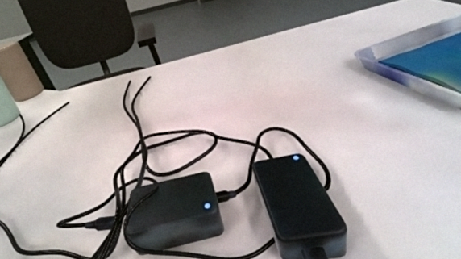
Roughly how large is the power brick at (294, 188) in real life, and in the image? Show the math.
Actual size: about 8.3 cm
Edge pixels: (283, 155), (315, 246)
Size in pixels = sqrt((315 - 283)^2 + (246 - 155)^2) = 96 px
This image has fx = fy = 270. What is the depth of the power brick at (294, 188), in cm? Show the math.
Depth = focal length * actual size / size in pixels = 270 * 8.3 / 96 = 23.3 cm
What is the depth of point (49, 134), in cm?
48.0
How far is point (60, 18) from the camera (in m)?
1.255
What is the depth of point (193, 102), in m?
0.464
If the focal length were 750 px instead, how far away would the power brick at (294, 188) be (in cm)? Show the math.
Depth = focal length * actual size / size in pixels = 750 * 8.3 / 96 = 64.8 cm
